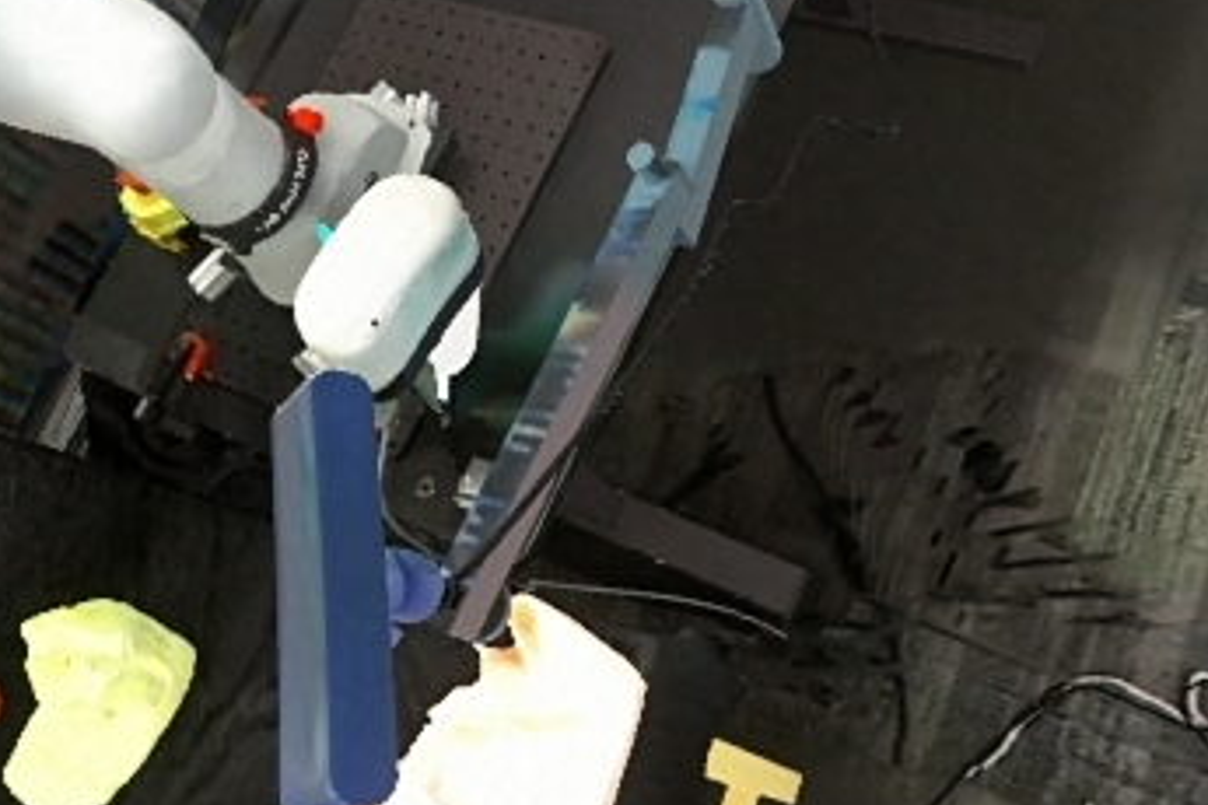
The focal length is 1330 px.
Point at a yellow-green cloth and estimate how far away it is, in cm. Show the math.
Pixel: (110, 666)
Endpoints: (15, 793), (136, 612)
Apparent span = √((136 − 15)² + (793 − 612)²) = 218 px
Real span ≈ 18.0 cm
Depth = focal length × real span ÷ apparent span = 1330 × 18.0 ÷ 218 = 109.8 cm
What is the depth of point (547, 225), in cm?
124.3
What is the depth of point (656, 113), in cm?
124.5
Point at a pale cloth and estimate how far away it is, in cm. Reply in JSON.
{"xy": [558, 761], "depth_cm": 93.8}
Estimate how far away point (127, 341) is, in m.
1.384
